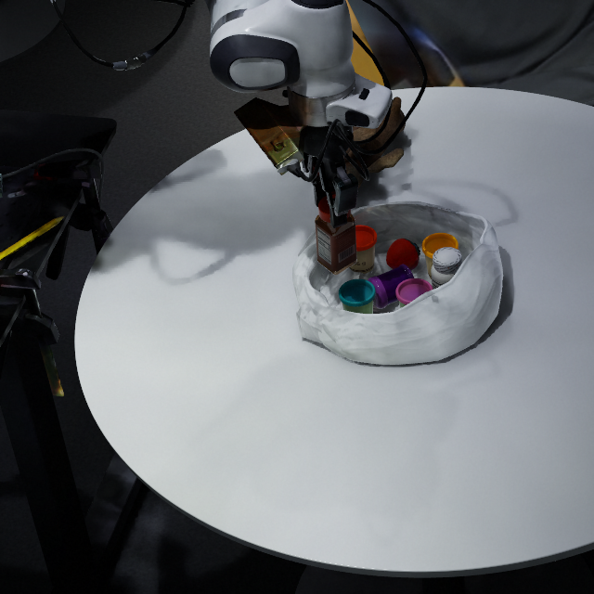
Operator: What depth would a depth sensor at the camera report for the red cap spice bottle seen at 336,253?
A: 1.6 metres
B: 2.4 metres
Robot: B
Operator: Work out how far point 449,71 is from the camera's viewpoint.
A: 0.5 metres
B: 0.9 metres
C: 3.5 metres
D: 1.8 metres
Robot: C
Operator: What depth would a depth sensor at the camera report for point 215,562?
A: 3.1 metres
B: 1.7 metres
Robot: A
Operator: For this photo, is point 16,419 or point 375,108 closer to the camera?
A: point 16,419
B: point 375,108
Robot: B
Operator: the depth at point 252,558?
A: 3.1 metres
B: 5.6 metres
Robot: A
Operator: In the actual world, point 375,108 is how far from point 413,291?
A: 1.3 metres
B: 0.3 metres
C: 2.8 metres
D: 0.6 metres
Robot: B
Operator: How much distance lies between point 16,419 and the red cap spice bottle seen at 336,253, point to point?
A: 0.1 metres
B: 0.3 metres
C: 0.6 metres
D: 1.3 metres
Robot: C
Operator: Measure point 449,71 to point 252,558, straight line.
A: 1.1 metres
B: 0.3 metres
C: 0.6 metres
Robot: A
